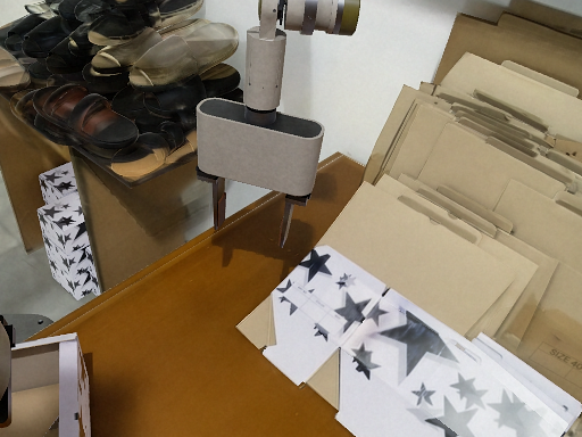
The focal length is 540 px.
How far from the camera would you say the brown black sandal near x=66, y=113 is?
about 112.4 cm
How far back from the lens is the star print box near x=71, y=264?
about 168.0 cm
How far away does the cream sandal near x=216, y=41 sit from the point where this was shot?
about 126.5 cm
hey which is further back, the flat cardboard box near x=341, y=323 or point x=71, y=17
point x=71, y=17
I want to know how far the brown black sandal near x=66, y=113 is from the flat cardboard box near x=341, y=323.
about 73.6 cm
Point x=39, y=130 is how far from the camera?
about 119.8 cm
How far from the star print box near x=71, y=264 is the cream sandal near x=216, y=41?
about 86.5 cm
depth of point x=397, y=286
about 80.7 cm
